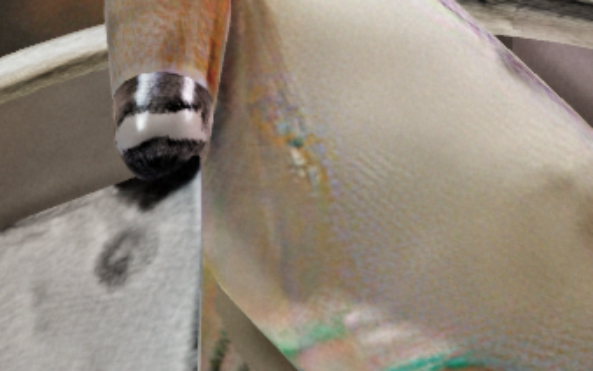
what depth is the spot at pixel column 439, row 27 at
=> Roughly 274 mm
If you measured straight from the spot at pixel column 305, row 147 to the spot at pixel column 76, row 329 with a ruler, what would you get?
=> Roughly 68 mm
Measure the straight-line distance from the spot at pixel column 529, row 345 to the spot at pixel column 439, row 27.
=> Roughly 69 mm
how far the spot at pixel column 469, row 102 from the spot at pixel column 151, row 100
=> Roughly 73 mm
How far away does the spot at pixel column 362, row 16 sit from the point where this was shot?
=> Roughly 273 mm
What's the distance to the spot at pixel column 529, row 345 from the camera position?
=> Roughly 250 mm
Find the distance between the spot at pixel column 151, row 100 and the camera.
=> Roughly 234 mm
